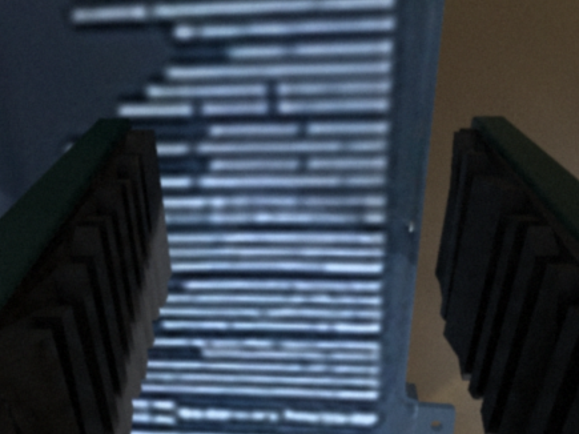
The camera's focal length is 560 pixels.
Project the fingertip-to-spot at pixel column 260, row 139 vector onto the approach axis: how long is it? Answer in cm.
Approximately 0.6 cm.
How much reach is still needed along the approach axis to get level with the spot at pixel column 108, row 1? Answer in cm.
Still 1.3 cm.
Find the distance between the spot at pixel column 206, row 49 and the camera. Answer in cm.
About 7.7 cm from the camera.
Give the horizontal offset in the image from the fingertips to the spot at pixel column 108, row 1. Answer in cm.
Maybe 2.6 cm to the left.
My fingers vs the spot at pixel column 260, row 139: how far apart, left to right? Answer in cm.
0.6 cm to the left to line up with the spot at pixel column 260, row 139.
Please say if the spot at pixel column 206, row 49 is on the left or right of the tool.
It's left for the spot at pixel column 206, row 49.
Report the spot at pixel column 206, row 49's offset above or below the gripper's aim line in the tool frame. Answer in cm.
The up/down move of the end effector in its own frame that lines it up with the spot at pixel column 206, row 49 is 1.9 cm up.
